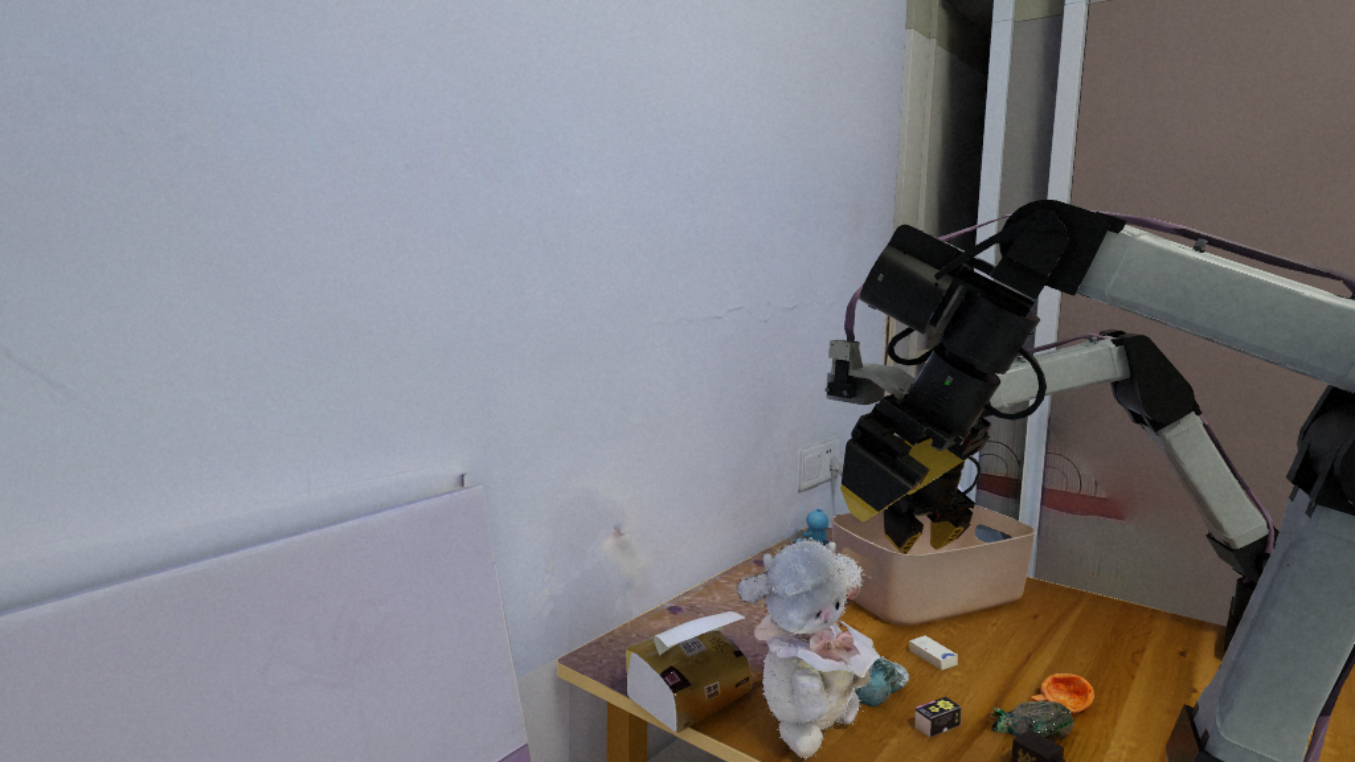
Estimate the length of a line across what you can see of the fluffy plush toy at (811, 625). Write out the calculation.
Physical span ≈ 20.4 cm
Edge pixels: (789, 543), (838, 724)
Span in the image = √((838 − 789)² + (724 − 543)²) = 188 px
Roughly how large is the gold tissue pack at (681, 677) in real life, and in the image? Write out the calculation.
Physical span ≈ 14.1 cm
Edge pixels: (631, 698), (742, 652)
Span in the image = √((742 − 631)² + (698 − 652)²) = 120 px
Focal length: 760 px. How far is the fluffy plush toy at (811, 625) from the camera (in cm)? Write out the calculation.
Depth = focal length × physical span / span in the image = 760 × 20.4 / 188 = 82.5 cm
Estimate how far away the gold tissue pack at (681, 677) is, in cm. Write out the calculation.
Depth = focal length × physical span / span in the image = 760 × 14.1 / 120 = 89.3 cm
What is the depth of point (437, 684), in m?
0.740
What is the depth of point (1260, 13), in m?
1.271
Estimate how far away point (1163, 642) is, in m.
1.054
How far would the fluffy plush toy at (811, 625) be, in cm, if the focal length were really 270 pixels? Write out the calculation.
Depth = focal length × physical span / span in the image = 270 × 20.4 / 188 = 29.3 cm
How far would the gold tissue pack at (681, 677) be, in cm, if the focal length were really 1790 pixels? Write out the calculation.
Depth = focal length × physical span / span in the image = 1790 × 14.1 / 120 = 210.3 cm
